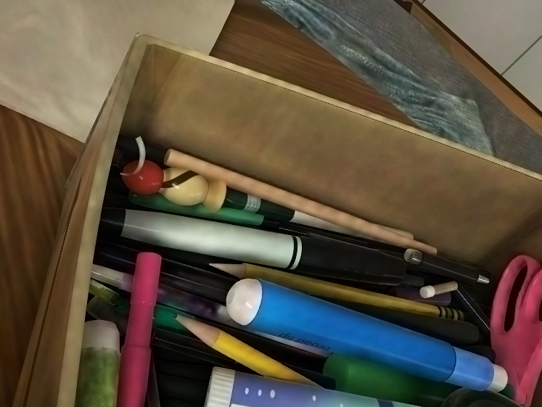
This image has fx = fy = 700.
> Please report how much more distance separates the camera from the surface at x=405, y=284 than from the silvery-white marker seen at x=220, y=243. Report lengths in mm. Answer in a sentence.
Along the optical axis, the surface at x=405, y=284 is offset behind the silvery-white marker seen at x=220, y=243 by 44 mm.
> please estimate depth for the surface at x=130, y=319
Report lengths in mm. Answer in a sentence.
The distance from the camera to the surface at x=130, y=319 is 247 mm.
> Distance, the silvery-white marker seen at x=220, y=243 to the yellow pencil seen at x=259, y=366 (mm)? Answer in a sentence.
The distance from the silvery-white marker seen at x=220, y=243 to the yellow pencil seen at x=259, y=366 is 56 mm.
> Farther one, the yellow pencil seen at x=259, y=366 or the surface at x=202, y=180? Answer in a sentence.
Between the yellow pencil seen at x=259, y=366 and the surface at x=202, y=180, the one lying at greater depth is the surface at x=202, y=180.
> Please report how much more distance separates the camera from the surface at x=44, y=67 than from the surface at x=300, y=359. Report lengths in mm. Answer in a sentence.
The distance from the camera to the surface at x=44, y=67 exceeds that to the surface at x=300, y=359 by 73 mm.
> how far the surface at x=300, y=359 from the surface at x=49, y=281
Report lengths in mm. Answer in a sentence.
The real-world distance between the surface at x=300, y=359 and the surface at x=49, y=281 is approximately 102 mm.
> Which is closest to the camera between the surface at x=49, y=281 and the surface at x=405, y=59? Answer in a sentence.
Of the surface at x=49, y=281 and the surface at x=405, y=59, the camera is closer to the surface at x=49, y=281.
